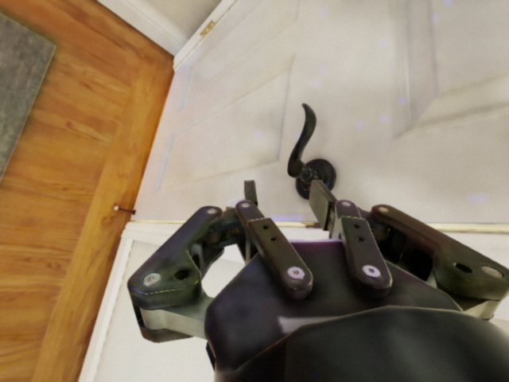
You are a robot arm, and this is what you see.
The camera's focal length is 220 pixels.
<question>How far do the fingertips need to slide left or right to match up with the spot at pixel <444, 97>? Measure in centimetres. Format: JSON Use signs: + is right.</question>
<answer>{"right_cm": 19.6}</answer>
<question>Report fingertip-to-spot at pixel <407, 48> range. Measure in centimetres. Format: JSON</question>
<answer>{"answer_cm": 29.9}</answer>
<question>Wrist camera view: which way, up or down, to aim the gripper at the spot at pixel <444, 97>? Format: JSON</question>
<answer>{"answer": "up"}</answer>
<question>How much farther forward along the tool axis is the spot at pixel <507, 172> than the fingertips? Measure in centimetres. Format: JSON</question>
<answer>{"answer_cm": 1.4}</answer>
<question>Left or right: which way must the jaws travel to line up with the spot at pixel <507, 172>? Format: JSON</question>
<answer>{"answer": "right"}</answer>
<question>How far ahead of the fingertips is the spot at pixel <444, 97>, measured along the gripper's pointing direction? Measure in centimetres. Format: JSON</question>
<answer>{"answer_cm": 9.9}</answer>
